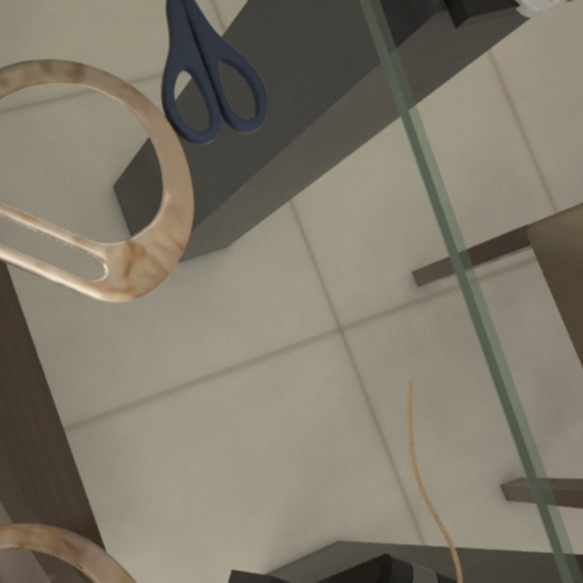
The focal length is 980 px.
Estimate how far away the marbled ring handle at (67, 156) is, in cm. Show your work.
Actual span ≈ 13.5 cm
Edge pixels: (20, 269), (103, 70)
Span in the image = sqrt((103 - 20)^2 + (269 - 70)^2) = 216 px
Depth = focal length * actual span / span in the image = 980 * 13.5 / 216 = 61.2 cm
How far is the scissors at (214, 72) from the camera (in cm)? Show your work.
Actual span ≈ 6.3 cm
Edge pixels: (162, 72), (257, 72)
Span in the image = 257 - 162 = 95 px
Depth = focal length * actual span / span in the image = 980 * 6.3 / 95 = 65.0 cm
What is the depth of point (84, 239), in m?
0.58
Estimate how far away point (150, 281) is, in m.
0.58
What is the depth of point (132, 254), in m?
0.58
